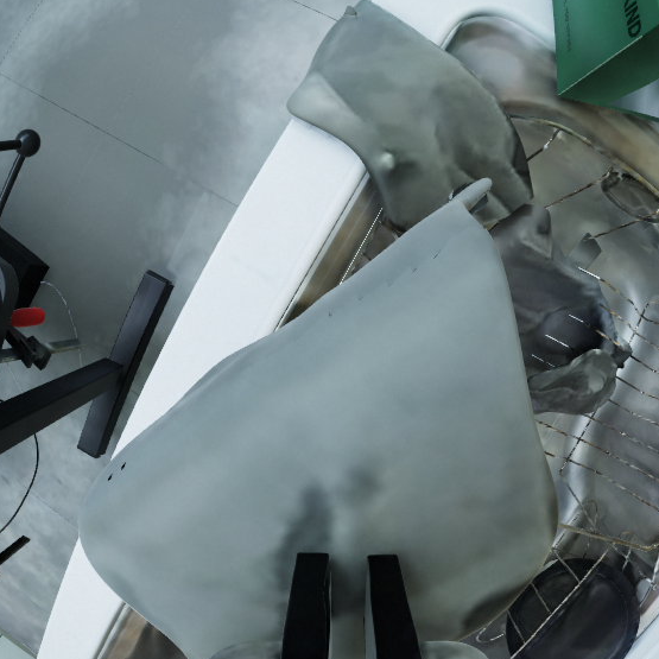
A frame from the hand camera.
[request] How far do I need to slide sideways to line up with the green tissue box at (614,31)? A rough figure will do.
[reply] The sideways correction needed to align the end effector with the green tissue box at (614,31) is 6 inches to the right.
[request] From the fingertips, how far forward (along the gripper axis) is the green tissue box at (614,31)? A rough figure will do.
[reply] Counting only the direction the gripper points, the green tissue box at (614,31) is ahead of the jaw tips by 4 inches.
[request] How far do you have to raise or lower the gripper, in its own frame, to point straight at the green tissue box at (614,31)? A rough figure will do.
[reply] In the gripper frame, the vertical correction needed to align with the green tissue box at (614,31) is 8 inches up.
